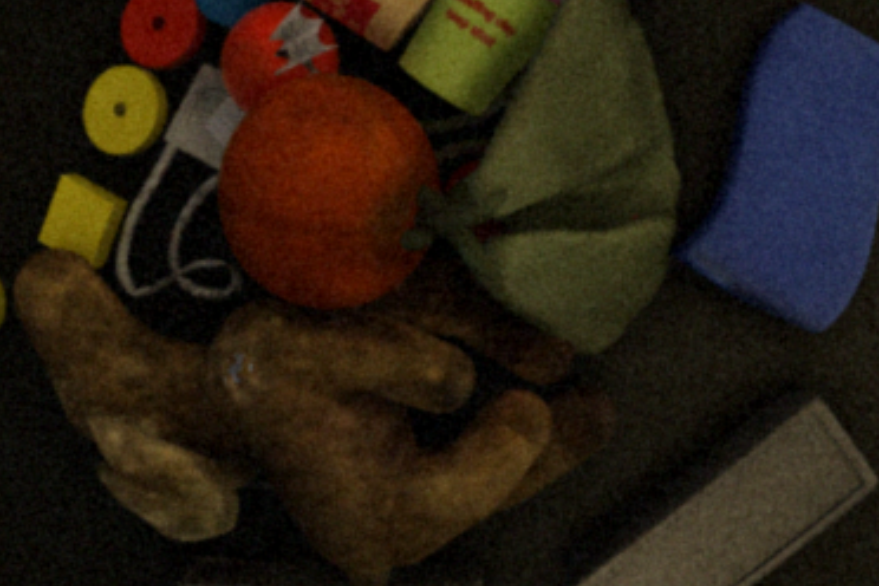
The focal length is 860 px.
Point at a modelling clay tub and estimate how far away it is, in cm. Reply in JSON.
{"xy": [469, 43], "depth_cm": 27.7}
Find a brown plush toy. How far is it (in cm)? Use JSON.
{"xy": [308, 365], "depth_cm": 28.2}
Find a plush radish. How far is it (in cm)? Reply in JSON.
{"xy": [327, 178], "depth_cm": 24.9}
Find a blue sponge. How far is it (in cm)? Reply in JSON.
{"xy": [856, 105], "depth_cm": 31.3}
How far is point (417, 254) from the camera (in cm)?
28.1
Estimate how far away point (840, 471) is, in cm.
33.1
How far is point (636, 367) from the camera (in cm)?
34.4
